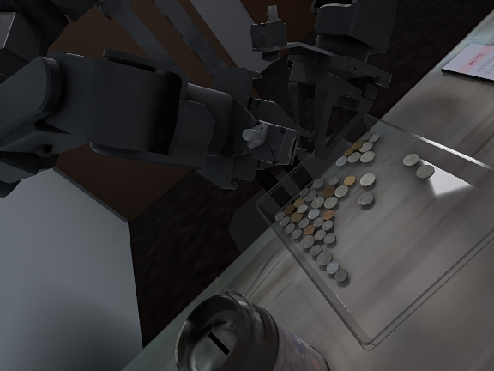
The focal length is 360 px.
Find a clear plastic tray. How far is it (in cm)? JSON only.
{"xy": [416, 242], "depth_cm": 45.5}
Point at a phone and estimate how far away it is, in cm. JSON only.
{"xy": [472, 57], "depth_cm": 60.9}
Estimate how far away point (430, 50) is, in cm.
199.2
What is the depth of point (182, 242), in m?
2.113
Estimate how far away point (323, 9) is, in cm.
36.1
